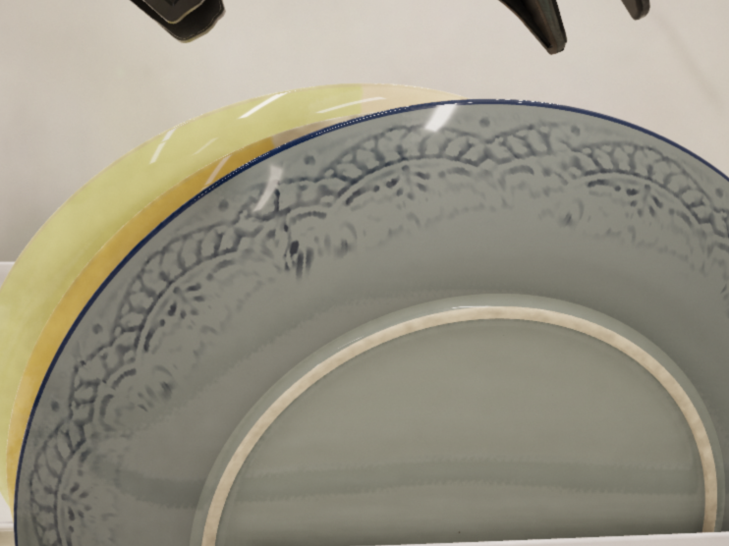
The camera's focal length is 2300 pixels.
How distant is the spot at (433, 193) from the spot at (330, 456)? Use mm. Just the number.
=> 70
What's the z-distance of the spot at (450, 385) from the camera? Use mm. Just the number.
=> 555
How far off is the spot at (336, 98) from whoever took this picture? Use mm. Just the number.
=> 664
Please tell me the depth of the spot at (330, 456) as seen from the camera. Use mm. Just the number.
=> 557
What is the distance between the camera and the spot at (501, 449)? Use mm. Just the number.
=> 568
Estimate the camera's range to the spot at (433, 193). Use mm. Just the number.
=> 539
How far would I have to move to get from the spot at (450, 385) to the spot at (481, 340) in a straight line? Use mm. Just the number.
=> 14
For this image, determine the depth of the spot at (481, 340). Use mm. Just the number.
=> 551
